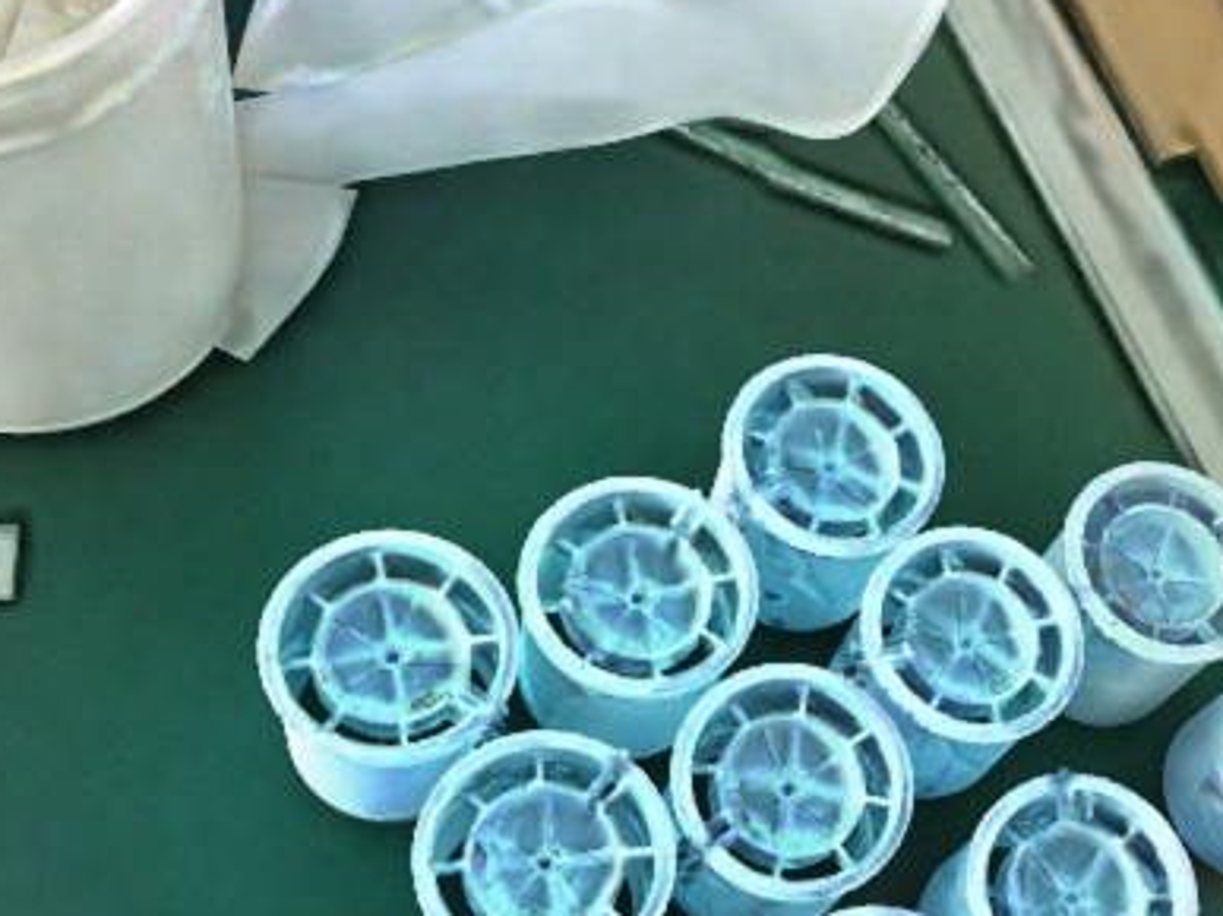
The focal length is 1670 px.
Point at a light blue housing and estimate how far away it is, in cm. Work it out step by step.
Pixel: (383, 671)
Edge pixels: (293, 758), (483, 562)
Size in pixels = √((483 − 293)² + (758 − 562)²) = 273 px
Actual size ≈ 6.4 cm
Distance from the camera = focal length × actual size ÷ size in pixels = 1670 × 6.4 ÷ 273 = 39.2 cm
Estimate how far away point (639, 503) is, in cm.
39.9
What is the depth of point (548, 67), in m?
0.44
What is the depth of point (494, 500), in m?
0.44
